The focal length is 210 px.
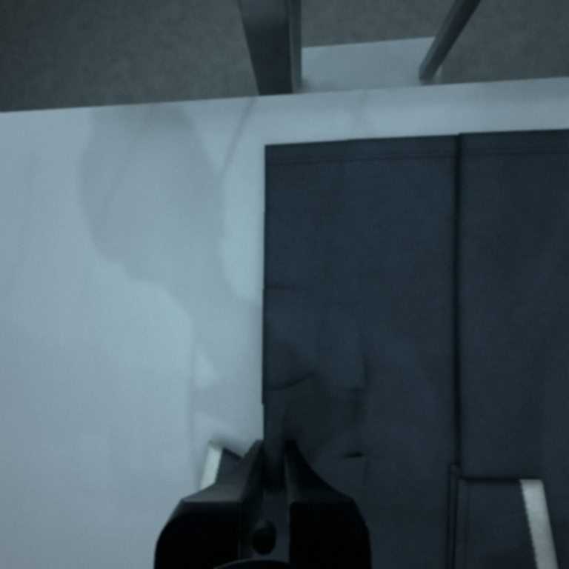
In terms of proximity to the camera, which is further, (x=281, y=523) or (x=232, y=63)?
(x=232, y=63)

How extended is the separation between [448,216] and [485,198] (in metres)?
0.027

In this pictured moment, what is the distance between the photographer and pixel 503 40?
852mm

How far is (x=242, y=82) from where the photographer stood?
3.114 ft

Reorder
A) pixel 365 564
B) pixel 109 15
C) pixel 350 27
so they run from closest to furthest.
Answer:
1. pixel 365 564
2. pixel 350 27
3. pixel 109 15

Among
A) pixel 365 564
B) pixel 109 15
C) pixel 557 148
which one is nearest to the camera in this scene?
pixel 365 564

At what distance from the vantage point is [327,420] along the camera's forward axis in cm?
16.1

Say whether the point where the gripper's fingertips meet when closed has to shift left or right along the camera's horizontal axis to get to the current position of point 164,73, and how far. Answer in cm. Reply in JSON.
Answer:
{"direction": "left", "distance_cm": 56.0}

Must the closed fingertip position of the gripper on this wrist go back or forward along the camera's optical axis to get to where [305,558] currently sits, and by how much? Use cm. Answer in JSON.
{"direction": "back", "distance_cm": 6.5}

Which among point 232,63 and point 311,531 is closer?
point 311,531

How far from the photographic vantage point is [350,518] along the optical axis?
64mm

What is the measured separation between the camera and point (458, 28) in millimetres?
512

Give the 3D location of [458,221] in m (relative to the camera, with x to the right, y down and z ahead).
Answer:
(0.137, -0.049, 0.163)

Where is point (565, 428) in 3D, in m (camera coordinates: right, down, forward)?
(0.211, 0.108, 0.156)

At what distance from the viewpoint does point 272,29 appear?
0.178m

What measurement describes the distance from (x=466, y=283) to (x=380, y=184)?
4.07 inches

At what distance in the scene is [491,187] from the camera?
0.161 meters

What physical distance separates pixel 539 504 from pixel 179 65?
1600 mm

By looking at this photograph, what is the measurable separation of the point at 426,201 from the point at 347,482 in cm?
23.5

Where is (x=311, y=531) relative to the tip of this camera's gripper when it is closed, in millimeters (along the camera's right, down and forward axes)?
(14, -32, -64)

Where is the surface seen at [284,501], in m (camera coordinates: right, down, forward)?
(0.000, 0.170, 0.162)

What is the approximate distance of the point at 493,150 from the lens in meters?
0.161

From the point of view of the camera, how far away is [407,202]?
170 mm

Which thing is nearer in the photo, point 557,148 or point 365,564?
point 365,564

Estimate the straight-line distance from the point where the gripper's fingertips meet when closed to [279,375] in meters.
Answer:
0.048

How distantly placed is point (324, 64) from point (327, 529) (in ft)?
3.268

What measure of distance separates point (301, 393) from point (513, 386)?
0.164 m
